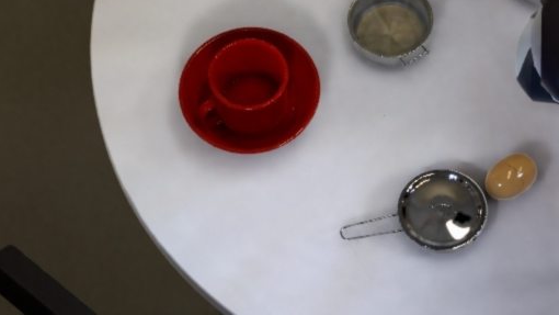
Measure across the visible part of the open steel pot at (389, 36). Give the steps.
Real span ≈ 10.0 cm
Edges: (347, 17), (432, 27)
Span in pixels = sqrt((432 - 347)^2 + (27 - 17)^2) = 86 px
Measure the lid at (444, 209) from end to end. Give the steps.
Real span ≈ 9.8 cm
Edges: (398, 209), (485, 209)
Span in pixels = 485 - 398 = 87 px
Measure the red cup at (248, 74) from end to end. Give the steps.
Real span ≈ 11.2 cm
Edges: (237, 132), (255, 39)
Span in pixels = sqrt((255 - 237)^2 + (132 - 39)^2) = 95 px
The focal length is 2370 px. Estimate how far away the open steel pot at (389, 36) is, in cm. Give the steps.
Distance = focal length * real span / span in pixels = 2370 * 10.0 / 86 = 275.6 cm
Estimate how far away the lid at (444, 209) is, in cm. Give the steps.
Distance = focal length * real span / span in pixels = 2370 * 9.8 / 87 = 267.0 cm
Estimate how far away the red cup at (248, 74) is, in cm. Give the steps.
Distance = focal length * real span / span in pixels = 2370 * 11.2 / 95 = 279.4 cm
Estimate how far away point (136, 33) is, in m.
2.837
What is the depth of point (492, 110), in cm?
275.7
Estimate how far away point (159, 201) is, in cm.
273.6
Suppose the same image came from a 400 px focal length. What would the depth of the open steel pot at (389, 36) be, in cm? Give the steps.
Distance = focal length * real span / span in pixels = 400 * 10.0 / 86 = 46.5 cm
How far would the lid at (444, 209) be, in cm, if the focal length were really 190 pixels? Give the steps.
Distance = focal length * real span / span in pixels = 190 * 9.8 / 87 = 21.4 cm
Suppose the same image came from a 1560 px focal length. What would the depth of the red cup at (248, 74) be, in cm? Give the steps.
Distance = focal length * real span / span in pixels = 1560 * 11.2 / 95 = 183.9 cm
